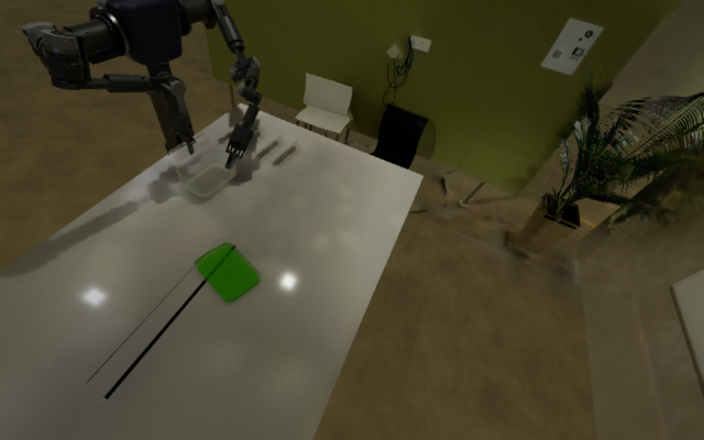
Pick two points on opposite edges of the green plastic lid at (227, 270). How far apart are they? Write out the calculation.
Actual span: about 15.9 cm
Edge pixels: (211, 285), (244, 257)
Span in pixels = sqrt((244 - 211)^2 + (285 - 257)^2) = 43 px
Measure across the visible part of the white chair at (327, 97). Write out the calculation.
Actual span: about 42.4 cm
Edge pixels: (320, 128), (331, 80)
Span in pixels = sqrt((331 - 320)^2 + (128 - 80)^2) = 49 px
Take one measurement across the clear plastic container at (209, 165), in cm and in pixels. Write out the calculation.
Actual span: about 19.5 cm
Edge pixels: (195, 155), (218, 189)
Span in pixels = sqrt((218 - 195)^2 + (189 - 155)^2) = 41 px
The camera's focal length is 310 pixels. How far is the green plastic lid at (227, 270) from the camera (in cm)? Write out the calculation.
Depth = focal length * actual span / span in pixels = 310 * 15.9 / 43 = 114.6 cm
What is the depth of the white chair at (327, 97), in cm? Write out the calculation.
Depth = focal length * actual span / span in pixels = 310 * 42.4 / 49 = 268.2 cm
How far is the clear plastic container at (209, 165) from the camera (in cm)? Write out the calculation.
Depth = focal length * actual span / span in pixels = 310 * 19.5 / 41 = 147.4 cm
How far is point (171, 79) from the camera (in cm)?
116.8
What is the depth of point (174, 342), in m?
1.029
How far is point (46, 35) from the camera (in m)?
0.843
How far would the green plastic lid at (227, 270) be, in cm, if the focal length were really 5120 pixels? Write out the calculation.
Depth = focal length * actual span / span in pixels = 5120 * 15.9 / 43 = 1893.2 cm
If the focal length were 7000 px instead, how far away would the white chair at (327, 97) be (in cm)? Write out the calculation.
Depth = focal length * actual span / span in pixels = 7000 * 42.4 / 49 = 6057.1 cm
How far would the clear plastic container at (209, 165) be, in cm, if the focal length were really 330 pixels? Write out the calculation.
Depth = focal length * actual span / span in pixels = 330 * 19.5 / 41 = 157.0 cm
